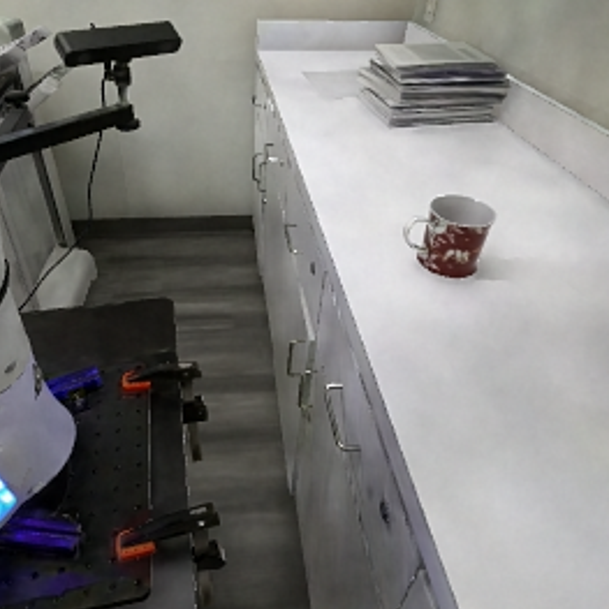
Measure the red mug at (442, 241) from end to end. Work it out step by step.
Actual size ~ 12.9 cm
Edge pixels: (432, 272), (459, 194)
Apparent size = sqrt((459 - 432)**2 + (272 - 194)**2) = 83 px
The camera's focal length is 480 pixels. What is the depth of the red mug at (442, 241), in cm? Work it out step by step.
Depth = focal length * actual size / apparent size = 480 * 12.9 / 83 = 74.6 cm
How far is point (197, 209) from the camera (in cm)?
227.7
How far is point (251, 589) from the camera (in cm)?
113.9
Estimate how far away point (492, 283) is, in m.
0.715
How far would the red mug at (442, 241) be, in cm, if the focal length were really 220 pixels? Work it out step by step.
Depth = focal length * actual size / apparent size = 220 * 12.9 / 83 = 34.2 cm
